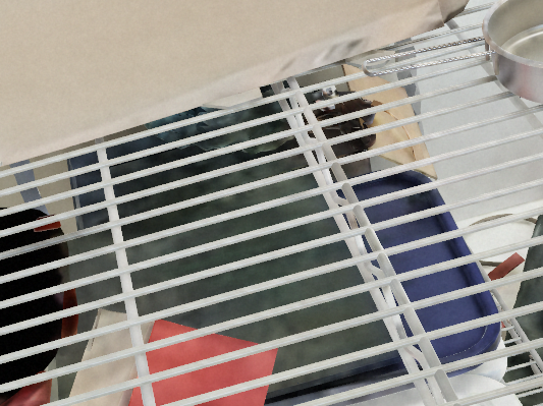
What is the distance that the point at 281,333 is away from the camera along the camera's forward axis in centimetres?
103.4

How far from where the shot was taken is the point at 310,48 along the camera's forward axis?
2.148ft

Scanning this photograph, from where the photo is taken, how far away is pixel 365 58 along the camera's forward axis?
66.0 cm

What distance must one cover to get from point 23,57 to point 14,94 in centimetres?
2.2

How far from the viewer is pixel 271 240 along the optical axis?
114.7 centimetres

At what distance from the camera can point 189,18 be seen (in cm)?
64.0

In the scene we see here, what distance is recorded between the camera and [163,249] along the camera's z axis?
1164 millimetres

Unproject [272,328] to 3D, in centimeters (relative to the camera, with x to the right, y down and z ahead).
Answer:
(0.1, 11.8, 104.1)

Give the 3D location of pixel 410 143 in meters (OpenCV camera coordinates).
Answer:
(0.072, -0.031, 0.589)

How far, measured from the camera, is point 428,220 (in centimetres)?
114.7

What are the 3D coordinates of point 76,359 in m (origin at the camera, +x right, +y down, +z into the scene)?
(-0.186, 0.151, 1.049)

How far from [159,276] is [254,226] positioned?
116 millimetres

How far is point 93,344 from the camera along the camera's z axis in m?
0.772

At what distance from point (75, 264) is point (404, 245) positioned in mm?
703

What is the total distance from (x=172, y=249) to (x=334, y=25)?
21.56 inches

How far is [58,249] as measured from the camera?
34.04 inches

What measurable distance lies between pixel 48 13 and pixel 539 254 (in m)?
0.922

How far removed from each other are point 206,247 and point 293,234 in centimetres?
60.5
